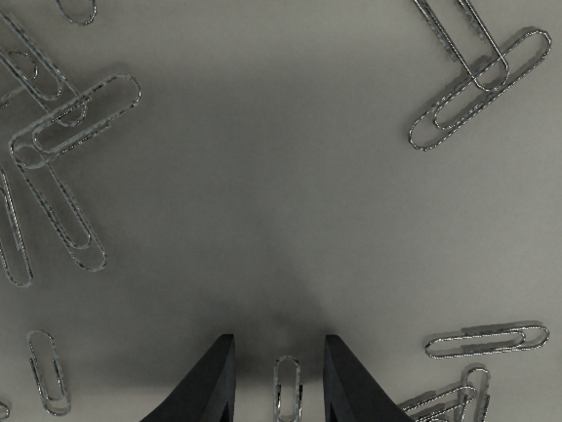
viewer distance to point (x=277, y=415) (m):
0.116
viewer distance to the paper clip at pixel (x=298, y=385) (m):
0.111
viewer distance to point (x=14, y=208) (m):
0.087
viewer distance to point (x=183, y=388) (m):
0.078
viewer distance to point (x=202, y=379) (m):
0.081
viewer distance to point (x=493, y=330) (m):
0.103
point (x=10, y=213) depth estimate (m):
0.087
